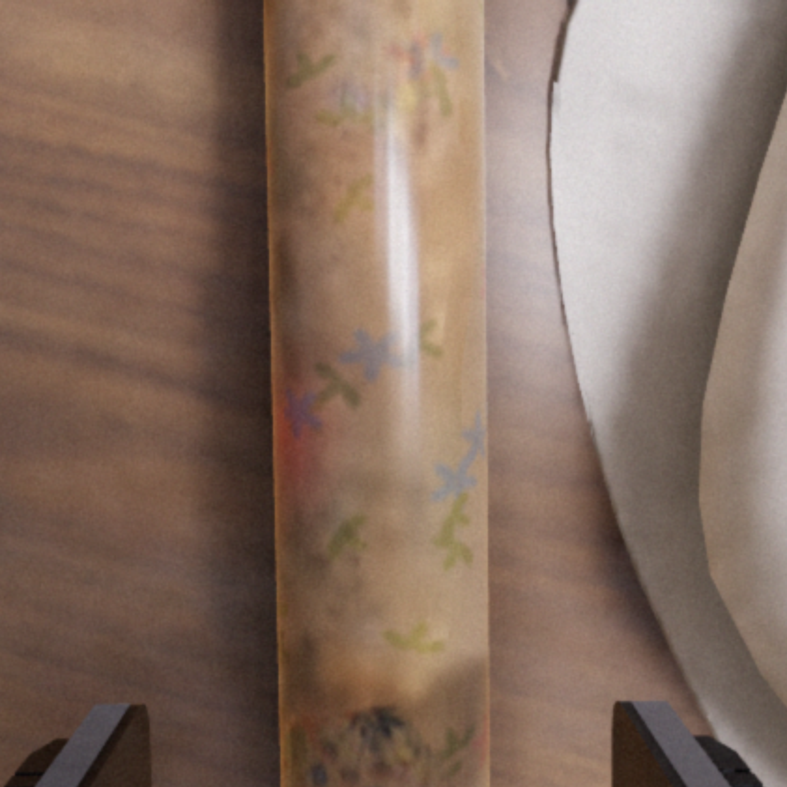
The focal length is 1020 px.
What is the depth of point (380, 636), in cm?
16.5
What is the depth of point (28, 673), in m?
0.207
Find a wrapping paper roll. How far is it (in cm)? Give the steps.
Location: (402, 458)
Edge pixels: (273, 404), (485, 402)
Size in pixels = √((485 − 273)² + (404 − 402)²) = 212 px
Real size ≈ 3.6 cm
Depth = focal length × real size / size in pixels = 1020 × 3.6 / 212 = 17.3 cm
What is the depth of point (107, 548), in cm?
20.5
